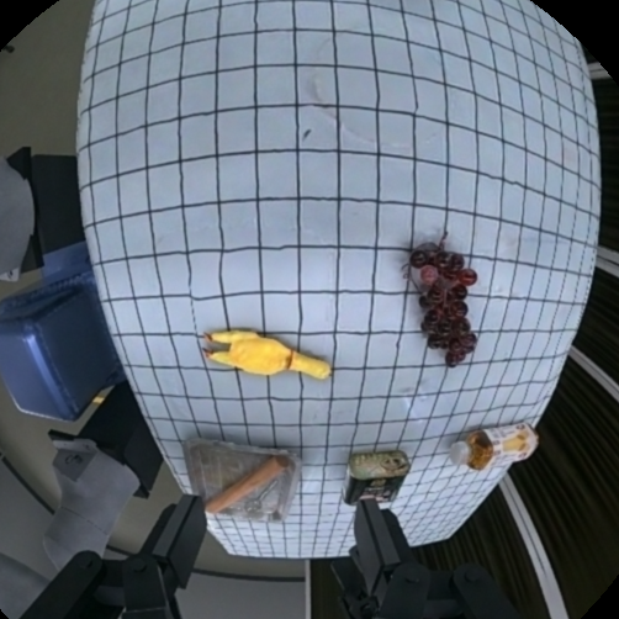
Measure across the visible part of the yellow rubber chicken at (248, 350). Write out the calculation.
Physical size ≈ 13.9 cm
Edge pixels: (204, 336), (325, 377)
Size in pixels = √((325 - 204)² + (377 - 336)²) = 128 px
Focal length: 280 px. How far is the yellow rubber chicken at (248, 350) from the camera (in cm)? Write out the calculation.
Depth = focal length · physical size / size in pixels = 280 · 13.9 / 128 = 30.4 cm
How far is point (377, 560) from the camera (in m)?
0.06
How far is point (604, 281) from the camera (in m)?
0.36
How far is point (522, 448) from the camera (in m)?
0.33
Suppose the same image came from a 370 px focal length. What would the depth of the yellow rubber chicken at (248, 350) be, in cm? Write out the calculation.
Depth = focal length · physical size / size in pixels = 370 · 13.9 / 128 = 40.2 cm
